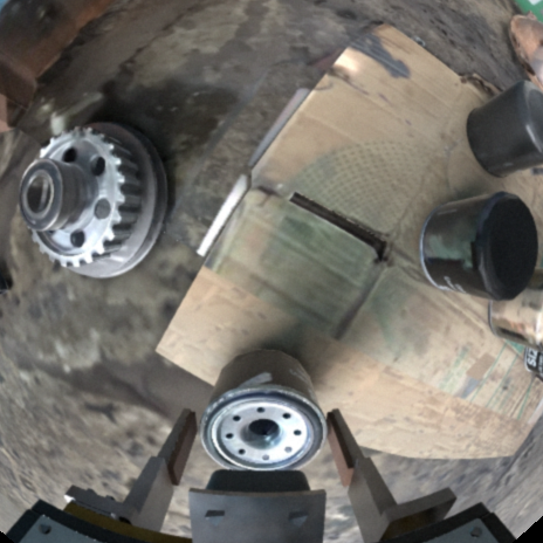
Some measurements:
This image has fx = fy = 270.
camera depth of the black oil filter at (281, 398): 12.4cm.
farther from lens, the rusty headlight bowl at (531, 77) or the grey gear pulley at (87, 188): The rusty headlight bowl.
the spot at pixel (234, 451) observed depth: 13.1cm.
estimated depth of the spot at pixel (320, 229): 17.4cm.
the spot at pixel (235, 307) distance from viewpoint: 17.8cm.
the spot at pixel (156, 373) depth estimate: 18.6cm.
